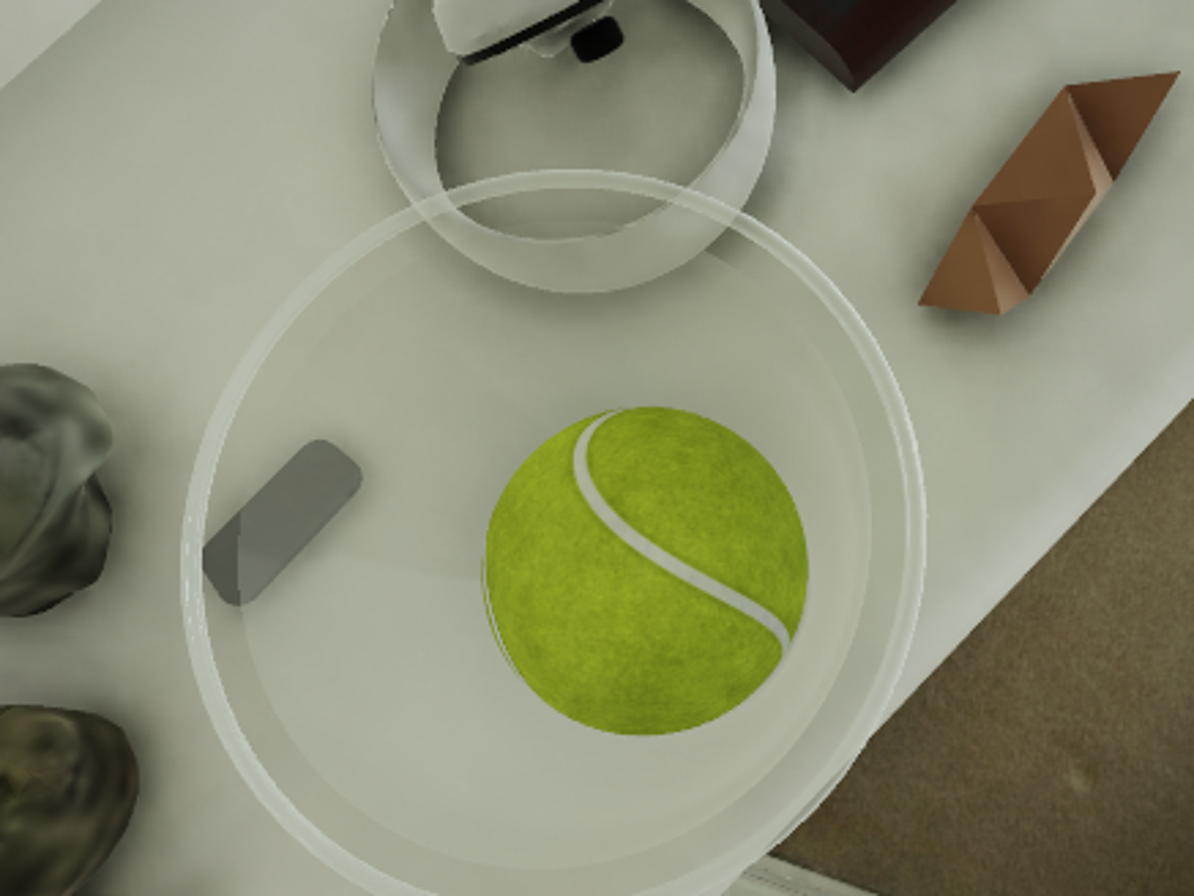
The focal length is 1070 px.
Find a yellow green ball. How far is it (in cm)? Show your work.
Position in the image: (687, 525)
Opposite edges: (481, 570), (808, 570)
Apparent size = 808 - 481 = 327 px
Actual size: about 5.8 cm
Depth = focal length * actual size / apparent size = 1070 * 5.8 / 327 = 19.0 cm
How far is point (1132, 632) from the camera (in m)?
1.37
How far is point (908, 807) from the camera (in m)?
1.35
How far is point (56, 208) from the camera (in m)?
0.28
